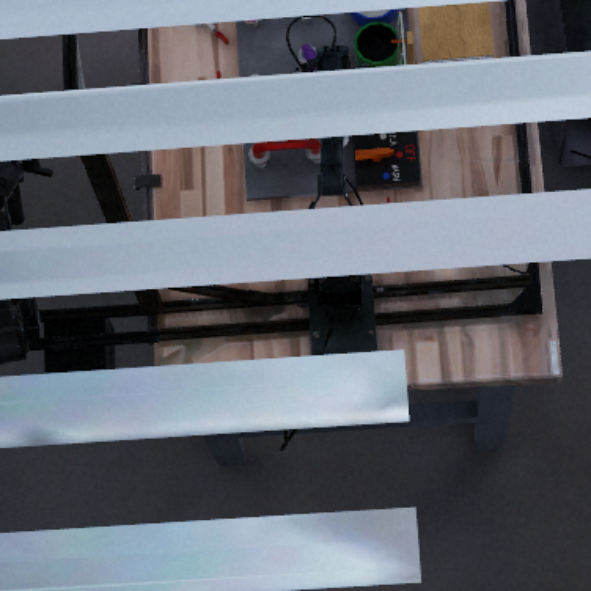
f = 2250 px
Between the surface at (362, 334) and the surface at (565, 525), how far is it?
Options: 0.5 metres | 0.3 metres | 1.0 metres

1.0 metres

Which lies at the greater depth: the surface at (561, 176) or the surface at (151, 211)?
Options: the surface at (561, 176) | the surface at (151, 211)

the surface at (561, 176)

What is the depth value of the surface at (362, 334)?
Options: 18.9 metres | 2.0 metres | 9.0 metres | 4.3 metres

4.3 metres

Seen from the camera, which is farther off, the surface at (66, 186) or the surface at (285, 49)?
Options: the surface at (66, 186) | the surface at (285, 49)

the surface at (66, 186)

